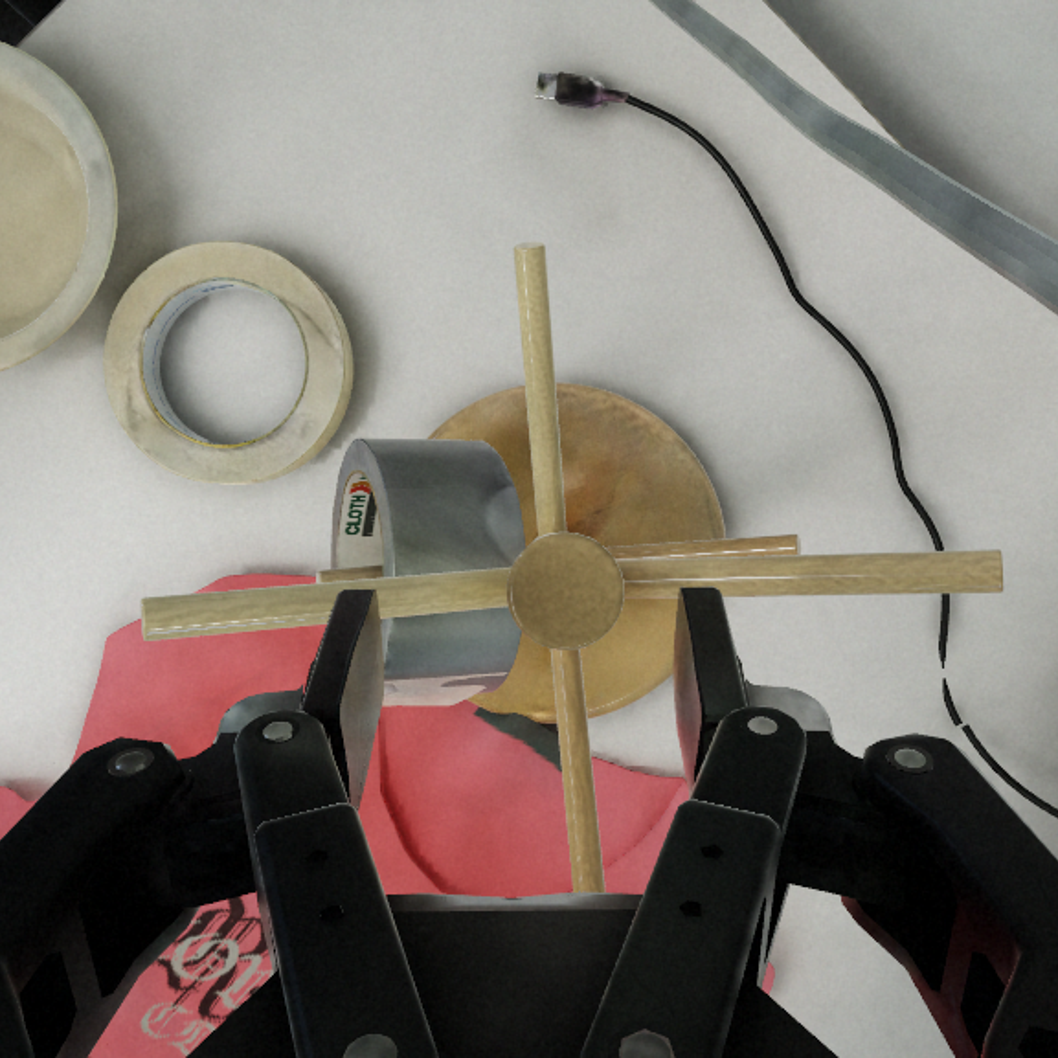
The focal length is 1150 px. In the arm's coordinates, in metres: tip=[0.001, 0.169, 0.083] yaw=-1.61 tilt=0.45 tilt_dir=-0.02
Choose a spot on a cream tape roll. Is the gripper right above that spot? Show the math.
Cream tape roll: at (186, 458)
Going straight down, the gripper lands at: (534, 617)
Offset right in the picture ≈ -0.175 m
Offset up in the picture ≈ 0.043 m
Picture right, in the arm's axes = (cos(yaw), sin(yaw)) = (cos(-1.61), sin(-1.61)) = (-0.039, -0.999)
Picture up, in the arm's axes = (-sin(yaw), cos(yaw)) = (0.999, -0.039)
Move = offset right * picture right + offset up * picture up = -0.175 * (-0.039, -0.999) + 0.043 * (0.999, -0.039) = (0.050, 0.173) m
Target = tip + move = (0.001, 0.169) + (0.050, 0.173) = (0.051, 0.342) m
Distance to move = sqrt(0.050^2 + 0.173^2) = 0.180 m
Lined up (within 0.02 m)? 0.180 >= 0.02, so no
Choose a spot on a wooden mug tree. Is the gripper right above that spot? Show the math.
Wooden mug tree: at (603, 607)
Going straight down, the gripper lands at: (534, 617)
Offset right in the picture ≈ 0.014 m
Offset up in the picture ≈ 0.003 m
Picture right, in the arm's axes = (cos(yaw), sin(yaw)) = (cos(-1.61), sin(-1.61)) = (-0.039, -0.999)
Picture up, in the arm's axes = (-sin(yaw), cos(yaw)) = (0.999, -0.039)
Move = offset right * picture right + offset up * picture up = 0.014 * (-0.039, -0.999) + 0.003 * (0.999, -0.039) = (0.002, -0.014) m
Target = tip + move = (0.001, 0.169) + (0.002, -0.014) = (0.003, 0.155) m
Distance to move = sqrt(0.002^2 + (-0.014)^2) = 0.014 m
Lined up (within 0.02 m)? 0.014 < 0.02, so yes
